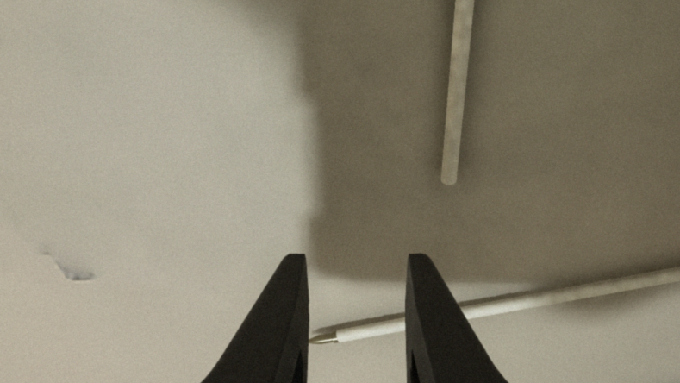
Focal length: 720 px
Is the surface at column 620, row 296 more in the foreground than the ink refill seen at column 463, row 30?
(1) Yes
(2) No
2
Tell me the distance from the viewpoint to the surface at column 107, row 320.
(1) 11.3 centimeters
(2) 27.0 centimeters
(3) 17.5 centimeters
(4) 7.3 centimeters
3
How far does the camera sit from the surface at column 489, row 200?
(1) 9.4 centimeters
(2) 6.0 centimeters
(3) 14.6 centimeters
3
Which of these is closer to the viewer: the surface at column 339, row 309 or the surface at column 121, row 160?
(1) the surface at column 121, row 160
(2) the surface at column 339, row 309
1
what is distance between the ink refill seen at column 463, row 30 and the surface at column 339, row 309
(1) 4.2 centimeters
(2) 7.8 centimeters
2
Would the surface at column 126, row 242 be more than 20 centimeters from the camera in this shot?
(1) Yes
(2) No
2
